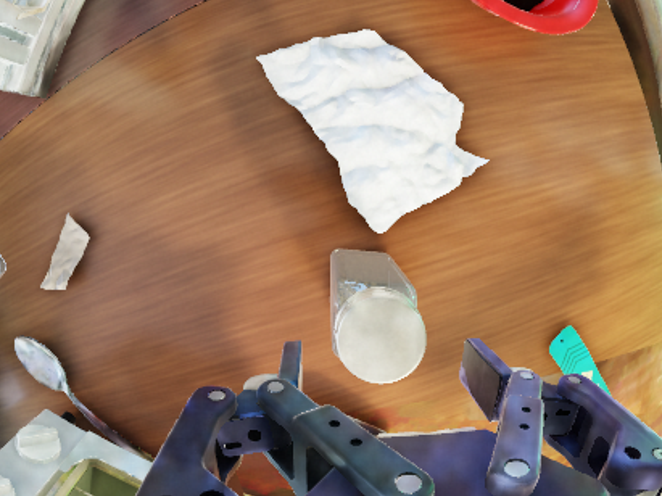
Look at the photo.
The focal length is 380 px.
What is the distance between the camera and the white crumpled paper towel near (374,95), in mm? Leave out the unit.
237
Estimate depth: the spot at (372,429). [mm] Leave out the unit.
280
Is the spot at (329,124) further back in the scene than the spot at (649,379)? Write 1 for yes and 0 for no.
0
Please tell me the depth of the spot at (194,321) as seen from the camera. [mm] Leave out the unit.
274
